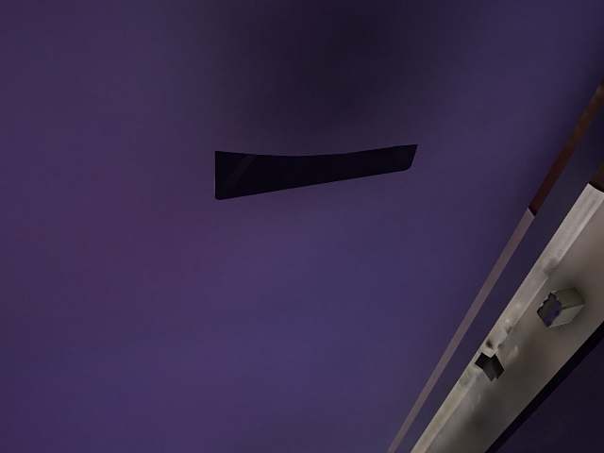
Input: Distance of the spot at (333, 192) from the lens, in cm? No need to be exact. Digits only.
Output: 25
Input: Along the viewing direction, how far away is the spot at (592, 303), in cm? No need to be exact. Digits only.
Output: 34
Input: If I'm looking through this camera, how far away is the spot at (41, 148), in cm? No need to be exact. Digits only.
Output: 19
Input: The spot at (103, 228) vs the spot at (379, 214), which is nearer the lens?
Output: spot at (103, 228)
